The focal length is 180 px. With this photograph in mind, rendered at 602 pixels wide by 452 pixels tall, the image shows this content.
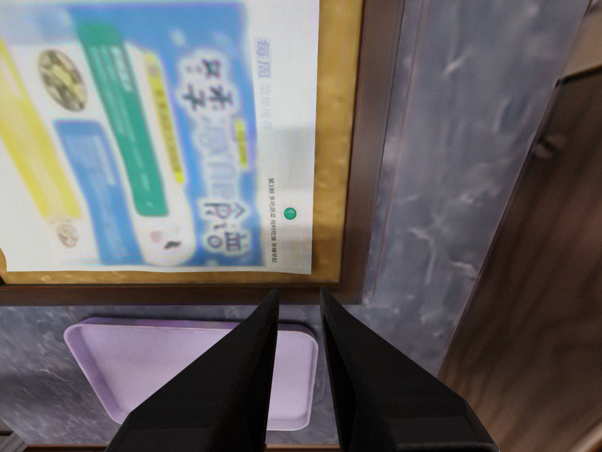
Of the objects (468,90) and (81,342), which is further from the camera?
(81,342)

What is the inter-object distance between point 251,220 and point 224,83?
0.337 ft

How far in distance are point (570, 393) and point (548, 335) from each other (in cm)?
3.9

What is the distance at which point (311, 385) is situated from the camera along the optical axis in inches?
9.51

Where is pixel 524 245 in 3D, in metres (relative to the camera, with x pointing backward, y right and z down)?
(-0.161, 0.204, 0.017)

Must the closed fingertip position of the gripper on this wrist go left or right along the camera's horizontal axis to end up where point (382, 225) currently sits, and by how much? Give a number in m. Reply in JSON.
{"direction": "right", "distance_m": 0.084}

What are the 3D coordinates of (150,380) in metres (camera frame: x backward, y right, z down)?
(-0.258, -0.221, 0.225)

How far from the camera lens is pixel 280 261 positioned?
6.73 inches

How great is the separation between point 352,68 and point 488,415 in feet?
1.205

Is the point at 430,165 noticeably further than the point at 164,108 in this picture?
Yes

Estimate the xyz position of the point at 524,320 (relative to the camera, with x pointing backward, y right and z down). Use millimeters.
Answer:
(-162, 205, 86)

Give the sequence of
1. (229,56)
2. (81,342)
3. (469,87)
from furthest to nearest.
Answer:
(81,342) → (469,87) → (229,56)

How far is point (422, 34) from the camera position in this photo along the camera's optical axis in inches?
5.07

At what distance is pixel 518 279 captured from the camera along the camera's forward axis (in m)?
0.165

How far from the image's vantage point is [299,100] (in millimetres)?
128

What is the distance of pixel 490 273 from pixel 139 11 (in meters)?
0.366

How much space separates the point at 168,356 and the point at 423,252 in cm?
35.1

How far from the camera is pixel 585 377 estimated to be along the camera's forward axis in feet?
0.416

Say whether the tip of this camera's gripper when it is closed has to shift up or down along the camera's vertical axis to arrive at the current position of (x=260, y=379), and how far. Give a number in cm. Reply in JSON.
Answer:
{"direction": "down", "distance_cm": 2.4}

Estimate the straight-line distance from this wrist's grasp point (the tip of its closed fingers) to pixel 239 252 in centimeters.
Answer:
8.5

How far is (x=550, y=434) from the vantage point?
0.145 m

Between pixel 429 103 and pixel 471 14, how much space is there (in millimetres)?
56

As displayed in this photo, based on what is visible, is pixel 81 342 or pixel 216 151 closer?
pixel 216 151

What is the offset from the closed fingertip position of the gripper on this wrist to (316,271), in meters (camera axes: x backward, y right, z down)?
(-0.070, 0.017, 0.003)

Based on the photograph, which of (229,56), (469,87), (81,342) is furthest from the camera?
(81,342)

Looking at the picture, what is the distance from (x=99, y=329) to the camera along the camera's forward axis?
0.224m

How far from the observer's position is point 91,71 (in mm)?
123
